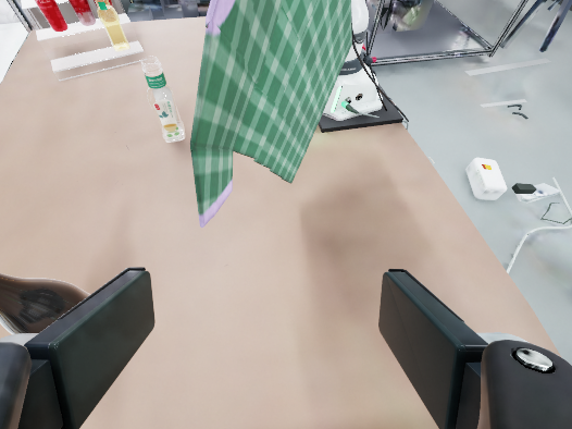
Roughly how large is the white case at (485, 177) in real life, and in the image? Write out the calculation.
Actual span ≈ 25.8 cm
Opposite edges: (479, 158), (493, 200)
Span in the image = √((493 - 479)² + (200 - 158)²) = 44 px
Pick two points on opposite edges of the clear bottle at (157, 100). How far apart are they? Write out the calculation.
Actual span ≈ 6.0 cm
Opposite edges: (149, 103), (173, 95)
Span in the image = √((173 - 149)² + (103 - 95)²) = 25 px
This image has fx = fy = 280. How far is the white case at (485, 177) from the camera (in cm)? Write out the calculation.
Distance = focal length · actual span / span in the image = 280 · 25.8 / 44 = 164.2 cm
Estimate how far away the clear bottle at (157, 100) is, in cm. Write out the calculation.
Distance = focal length · actual span / span in the image = 280 · 6.0 / 25 = 67.2 cm
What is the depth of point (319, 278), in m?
0.548
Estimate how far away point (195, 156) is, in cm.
21.9
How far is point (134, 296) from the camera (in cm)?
8.0
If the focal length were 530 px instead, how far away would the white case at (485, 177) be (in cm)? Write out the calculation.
Distance = focal length · actual span / span in the image = 530 · 25.8 / 44 = 310.8 cm
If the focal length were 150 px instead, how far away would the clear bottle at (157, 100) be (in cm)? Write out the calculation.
Distance = focal length · actual span / span in the image = 150 · 6.0 / 25 = 36.0 cm
